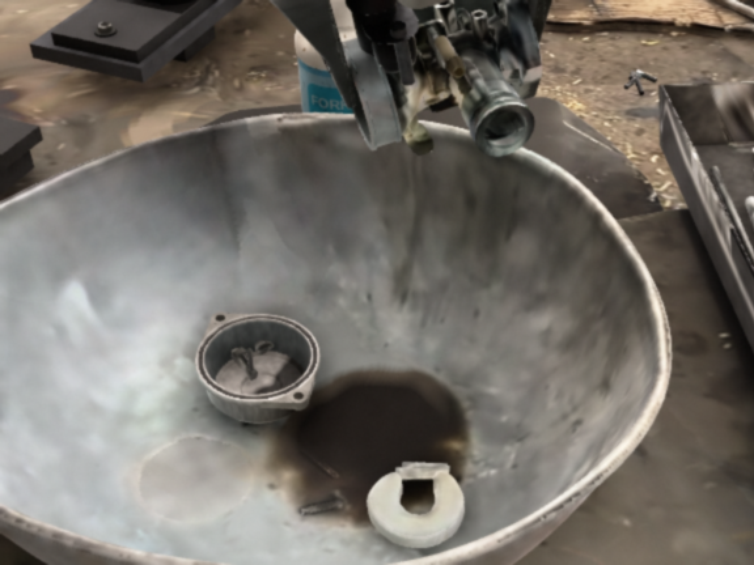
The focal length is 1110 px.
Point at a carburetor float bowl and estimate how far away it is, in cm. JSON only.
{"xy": [269, 389], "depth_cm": 52.2}
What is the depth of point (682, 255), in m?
0.632
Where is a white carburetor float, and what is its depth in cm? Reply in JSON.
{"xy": [388, 502], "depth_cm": 46.5}
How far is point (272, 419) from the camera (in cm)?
50.2
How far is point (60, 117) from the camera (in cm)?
82.8
